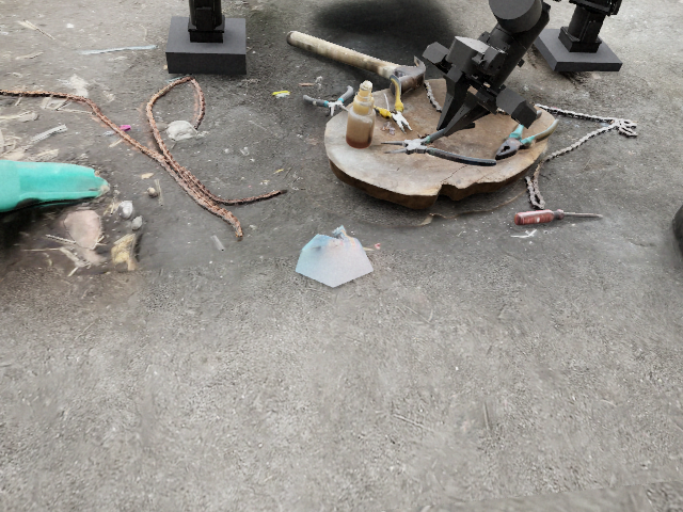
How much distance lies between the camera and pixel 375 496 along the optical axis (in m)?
0.598

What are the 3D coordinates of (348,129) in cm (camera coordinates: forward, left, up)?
(84.9, -1.0, 18.7)

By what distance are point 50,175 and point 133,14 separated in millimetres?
503

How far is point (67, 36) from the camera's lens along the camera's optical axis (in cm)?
110.3

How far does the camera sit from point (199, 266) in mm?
774

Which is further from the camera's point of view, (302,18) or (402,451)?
(302,18)

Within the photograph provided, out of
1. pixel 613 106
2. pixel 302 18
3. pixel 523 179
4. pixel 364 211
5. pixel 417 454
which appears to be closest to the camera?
pixel 417 454

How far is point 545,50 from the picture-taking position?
1.163 m

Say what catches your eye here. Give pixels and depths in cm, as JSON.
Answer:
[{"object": "silver bicycle chain", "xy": [621, 125], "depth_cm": 104.0}, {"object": "dark grey handled pliers", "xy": [409, 148], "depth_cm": 80.9}, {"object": "brownish bottle", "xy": [365, 120], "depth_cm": 82.5}, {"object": "rusty chain", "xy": [6, 94], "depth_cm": 98.3}, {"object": "plastic scrap", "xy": [322, 253], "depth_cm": 77.8}]

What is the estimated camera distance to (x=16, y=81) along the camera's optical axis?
3.313 ft

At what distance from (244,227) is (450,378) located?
364 millimetres

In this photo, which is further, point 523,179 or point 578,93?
point 578,93

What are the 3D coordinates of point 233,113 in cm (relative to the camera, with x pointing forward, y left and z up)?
(100.3, 18.9, 24.9)

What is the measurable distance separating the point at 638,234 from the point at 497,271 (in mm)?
270

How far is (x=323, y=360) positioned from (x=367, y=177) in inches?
11.06

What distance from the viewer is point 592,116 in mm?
1054

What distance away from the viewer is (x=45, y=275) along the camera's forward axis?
0.751m

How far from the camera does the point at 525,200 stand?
2.974 ft
